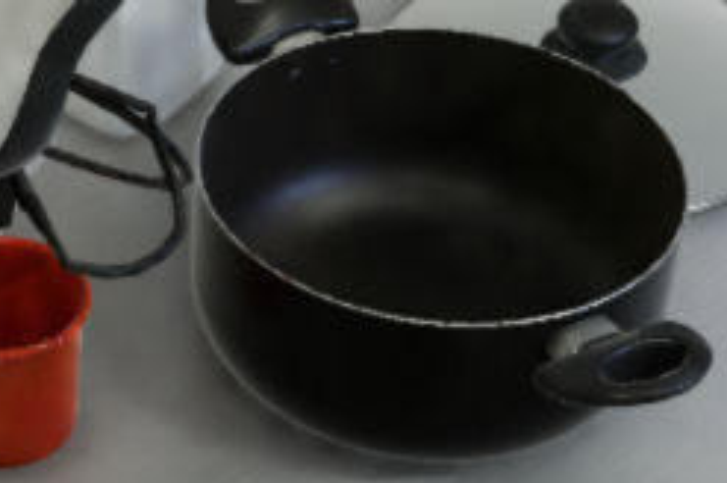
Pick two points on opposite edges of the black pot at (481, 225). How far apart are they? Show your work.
Actual size: about 25.4 cm
Edges: (192, 231), (682, 231)
Size in the image = 682 - 192 = 490 px
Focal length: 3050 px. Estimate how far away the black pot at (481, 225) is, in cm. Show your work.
Distance from the camera = focal length * actual size / size in the image = 3050 * 25.4 / 490 = 158.1 cm
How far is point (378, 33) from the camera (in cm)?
158.9
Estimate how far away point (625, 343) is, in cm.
139.9
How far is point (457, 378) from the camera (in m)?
1.434
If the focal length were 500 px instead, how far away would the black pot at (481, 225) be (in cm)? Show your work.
Distance from the camera = focal length * actual size / size in the image = 500 * 25.4 / 490 = 25.9 cm
